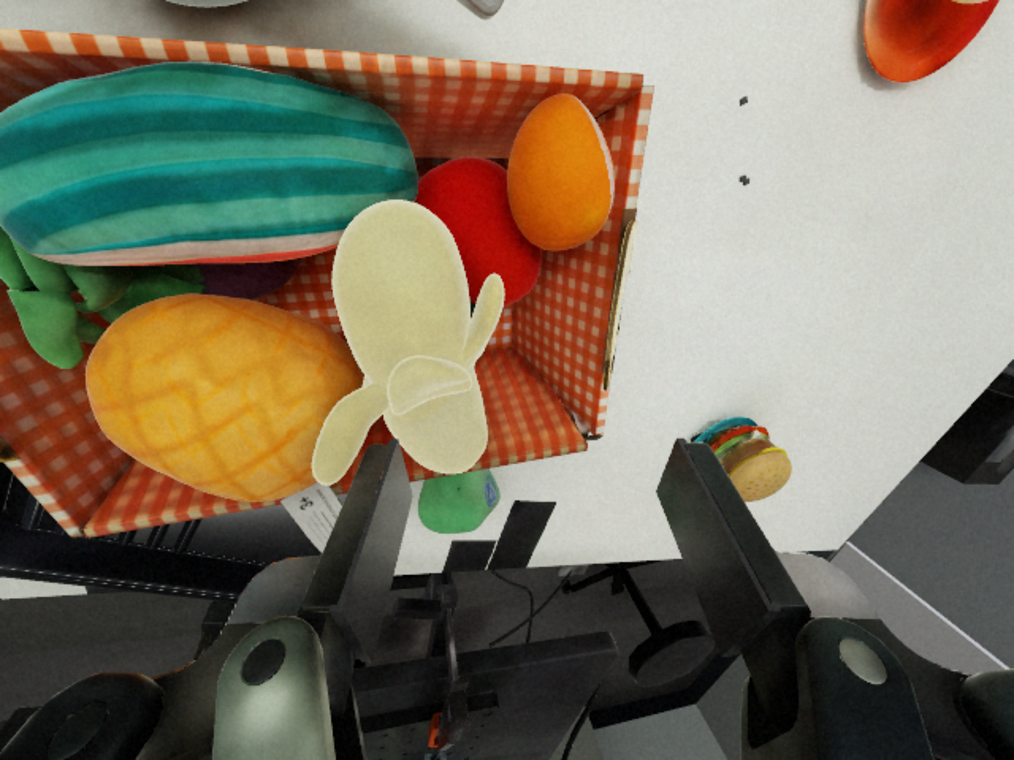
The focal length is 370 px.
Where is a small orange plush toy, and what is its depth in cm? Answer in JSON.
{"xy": [555, 173], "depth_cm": 13.4}
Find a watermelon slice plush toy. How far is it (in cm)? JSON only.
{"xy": [149, 192], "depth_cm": 9.8}
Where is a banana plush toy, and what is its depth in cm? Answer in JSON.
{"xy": [411, 342], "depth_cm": 13.8}
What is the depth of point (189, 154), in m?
0.098
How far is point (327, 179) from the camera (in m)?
0.120
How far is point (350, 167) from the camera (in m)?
0.125
